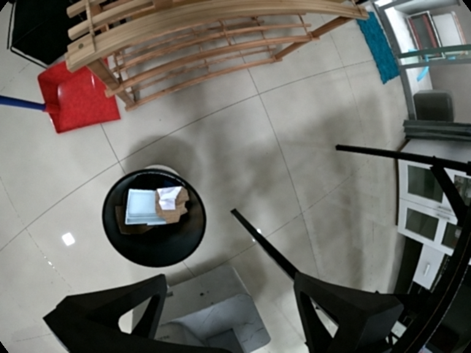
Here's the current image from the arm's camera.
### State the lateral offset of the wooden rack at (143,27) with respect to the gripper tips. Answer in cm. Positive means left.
+11.5

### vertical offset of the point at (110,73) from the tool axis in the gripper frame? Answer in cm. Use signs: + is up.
+23.5

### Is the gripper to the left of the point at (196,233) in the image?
no

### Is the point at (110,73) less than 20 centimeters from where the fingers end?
no

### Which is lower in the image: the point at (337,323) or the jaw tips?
the point at (337,323)

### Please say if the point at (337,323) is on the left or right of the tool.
right

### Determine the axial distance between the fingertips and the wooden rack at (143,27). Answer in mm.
98

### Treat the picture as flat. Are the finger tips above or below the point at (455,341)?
above

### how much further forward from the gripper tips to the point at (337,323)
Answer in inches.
4.0

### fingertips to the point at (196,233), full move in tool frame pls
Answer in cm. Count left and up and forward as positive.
+10.2, -13.2, +38.5

